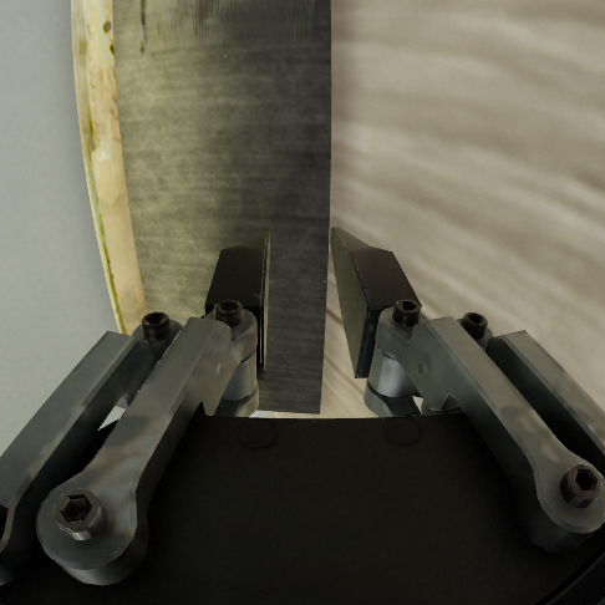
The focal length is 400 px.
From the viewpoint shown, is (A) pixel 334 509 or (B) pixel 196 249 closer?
(A) pixel 334 509

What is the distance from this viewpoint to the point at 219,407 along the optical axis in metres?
0.075

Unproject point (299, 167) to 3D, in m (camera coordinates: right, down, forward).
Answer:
(-0.001, -0.044, 0.125)

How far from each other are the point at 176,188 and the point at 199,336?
0.095m

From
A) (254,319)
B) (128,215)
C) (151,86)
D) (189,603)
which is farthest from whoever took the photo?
(128,215)

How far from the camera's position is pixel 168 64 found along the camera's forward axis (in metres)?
0.108

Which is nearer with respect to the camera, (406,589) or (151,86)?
(406,589)

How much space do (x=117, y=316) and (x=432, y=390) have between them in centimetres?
14.4

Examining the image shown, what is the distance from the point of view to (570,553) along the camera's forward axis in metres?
0.033

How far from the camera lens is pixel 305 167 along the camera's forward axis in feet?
0.408

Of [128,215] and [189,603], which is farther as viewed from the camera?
[128,215]

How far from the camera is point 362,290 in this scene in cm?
8.5

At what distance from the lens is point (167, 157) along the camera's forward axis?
12.7cm

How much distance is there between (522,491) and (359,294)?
0.057 metres

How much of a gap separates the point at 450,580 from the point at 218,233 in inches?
5.11

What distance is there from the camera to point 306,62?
10.6 cm

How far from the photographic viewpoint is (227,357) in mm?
63

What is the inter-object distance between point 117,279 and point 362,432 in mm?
132

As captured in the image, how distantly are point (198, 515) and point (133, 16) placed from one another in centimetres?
14.0

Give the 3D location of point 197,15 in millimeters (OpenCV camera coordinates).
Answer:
(-32, -90, 99)

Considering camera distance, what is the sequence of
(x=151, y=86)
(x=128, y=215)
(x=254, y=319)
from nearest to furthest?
(x=254, y=319)
(x=151, y=86)
(x=128, y=215)

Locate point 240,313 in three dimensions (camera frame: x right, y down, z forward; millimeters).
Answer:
(-11, 2, 69)

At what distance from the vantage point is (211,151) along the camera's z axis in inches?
4.89
